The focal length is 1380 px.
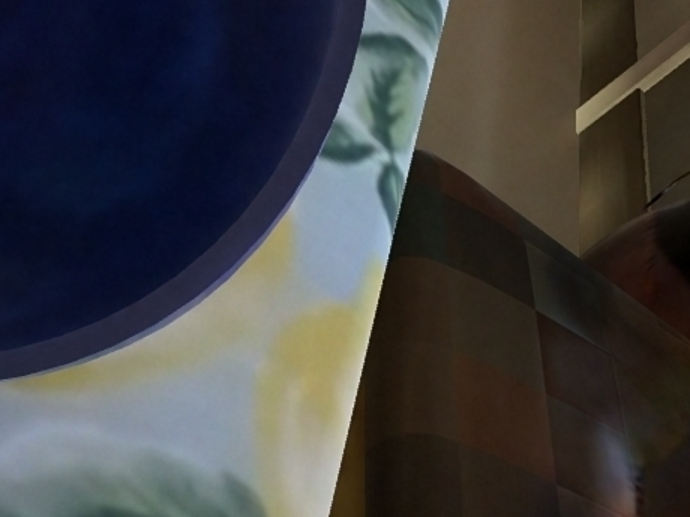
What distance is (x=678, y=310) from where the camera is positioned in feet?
4.186

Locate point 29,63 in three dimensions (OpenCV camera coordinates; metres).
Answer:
(-0.035, -0.022, 0.151)

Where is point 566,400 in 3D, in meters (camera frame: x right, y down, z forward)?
(0.132, 0.085, 0.826)

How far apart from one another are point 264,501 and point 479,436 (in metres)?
0.594

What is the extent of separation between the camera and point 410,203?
849 millimetres

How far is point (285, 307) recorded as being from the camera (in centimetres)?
19.4

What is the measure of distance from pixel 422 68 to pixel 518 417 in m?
0.543

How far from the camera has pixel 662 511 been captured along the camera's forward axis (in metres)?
0.832

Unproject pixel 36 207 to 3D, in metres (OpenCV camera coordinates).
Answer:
(-0.032, -0.005, 0.142)

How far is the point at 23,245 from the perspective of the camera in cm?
13.7

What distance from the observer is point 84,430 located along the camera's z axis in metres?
0.157

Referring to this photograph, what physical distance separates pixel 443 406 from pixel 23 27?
61.7cm

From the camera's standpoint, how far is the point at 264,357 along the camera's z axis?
7.30 inches

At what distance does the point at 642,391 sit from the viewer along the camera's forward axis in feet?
2.932

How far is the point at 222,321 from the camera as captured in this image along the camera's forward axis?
7.23 inches

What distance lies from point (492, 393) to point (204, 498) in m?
0.628

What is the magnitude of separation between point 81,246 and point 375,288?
0.278ft

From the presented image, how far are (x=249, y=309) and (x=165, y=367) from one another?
2.1 cm
